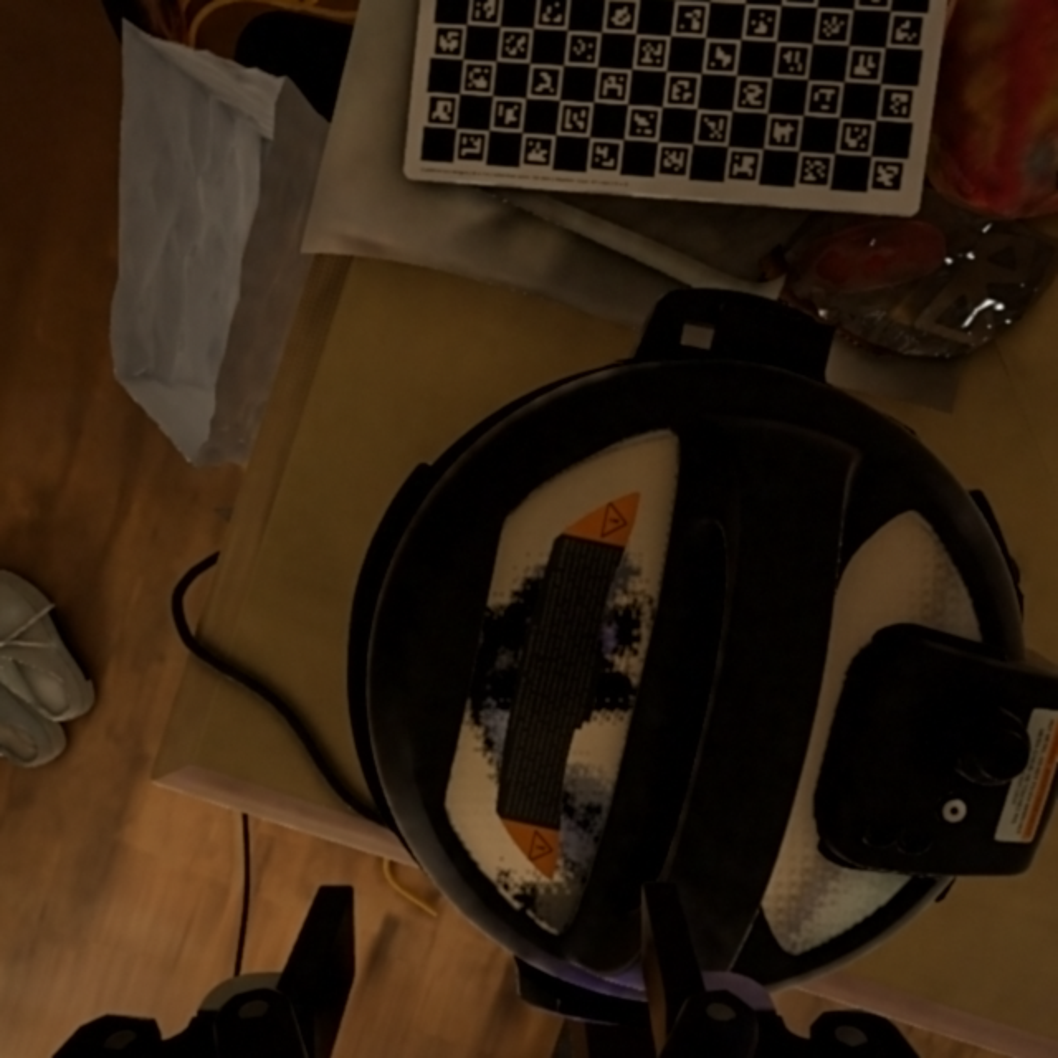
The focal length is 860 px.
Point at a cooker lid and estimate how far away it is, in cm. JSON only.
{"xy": [744, 602], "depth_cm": 25.8}
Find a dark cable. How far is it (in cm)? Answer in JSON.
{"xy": [179, 612], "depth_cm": 57.7}
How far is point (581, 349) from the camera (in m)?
0.558
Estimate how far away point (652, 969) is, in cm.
16.6
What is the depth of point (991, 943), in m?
0.619
